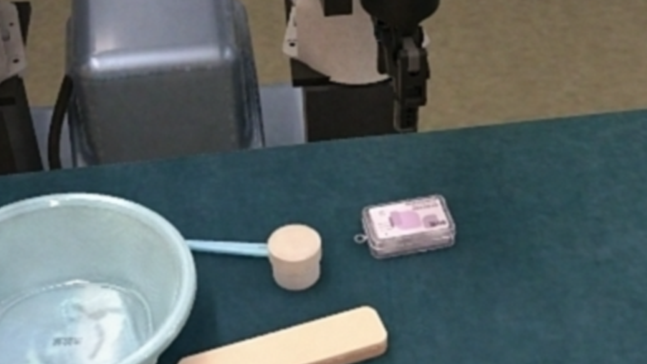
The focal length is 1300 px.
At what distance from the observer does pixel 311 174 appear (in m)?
1.486

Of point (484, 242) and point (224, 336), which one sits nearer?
point (224, 336)

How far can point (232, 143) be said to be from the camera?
1.710m

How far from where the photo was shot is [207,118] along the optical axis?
1676 mm

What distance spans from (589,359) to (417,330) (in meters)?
0.174

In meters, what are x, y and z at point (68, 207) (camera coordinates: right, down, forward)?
(-0.255, 0.026, 1.339)

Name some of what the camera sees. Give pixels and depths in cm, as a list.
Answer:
- dental floss box (406,217): 139.1 cm
- light blue basin (91,296): 134.9 cm
- light blue toothbrush (196,245): 139.5 cm

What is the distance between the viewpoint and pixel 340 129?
1.648 meters

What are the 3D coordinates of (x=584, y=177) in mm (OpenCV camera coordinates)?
(298, -5, 1467)

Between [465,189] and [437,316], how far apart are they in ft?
0.644

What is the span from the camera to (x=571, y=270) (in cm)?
135.9

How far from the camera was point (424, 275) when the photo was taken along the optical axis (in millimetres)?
1361

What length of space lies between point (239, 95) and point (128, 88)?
138 mm

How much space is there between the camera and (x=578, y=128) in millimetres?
1533

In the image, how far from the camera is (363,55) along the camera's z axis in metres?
1.582

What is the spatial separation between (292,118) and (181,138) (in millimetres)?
456
